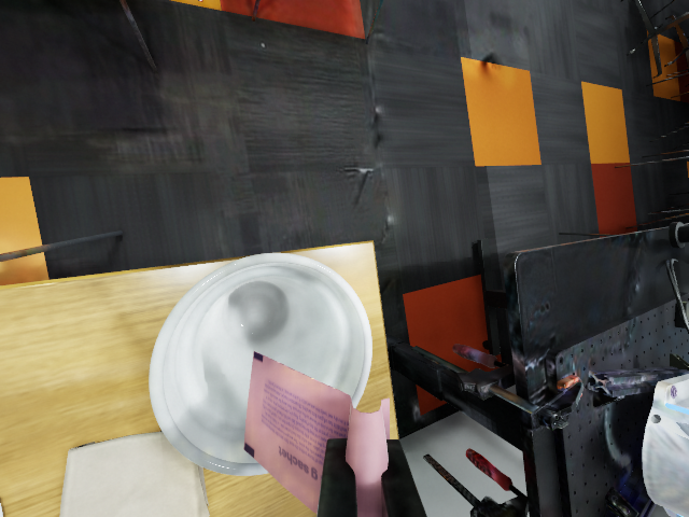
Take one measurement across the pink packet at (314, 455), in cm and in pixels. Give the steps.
Real span ≈ 3.5 cm
Edge pixels: (308, 507), (323, 383)
Apparent span = √((323 − 308)² + (507 − 383)²) = 125 px
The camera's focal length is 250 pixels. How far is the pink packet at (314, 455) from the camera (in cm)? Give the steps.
Depth = focal length × real span ÷ apparent span = 250 × 3.5 ÷ 125 = 7.0 cm
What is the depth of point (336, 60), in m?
1.132
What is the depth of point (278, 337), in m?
0.218
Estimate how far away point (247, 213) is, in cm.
97.2
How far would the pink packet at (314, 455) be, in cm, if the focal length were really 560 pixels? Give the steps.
Depth = focal length × real span ÷ apparent span = 560 × 3.5 ÷ 125 = 15.7 cm
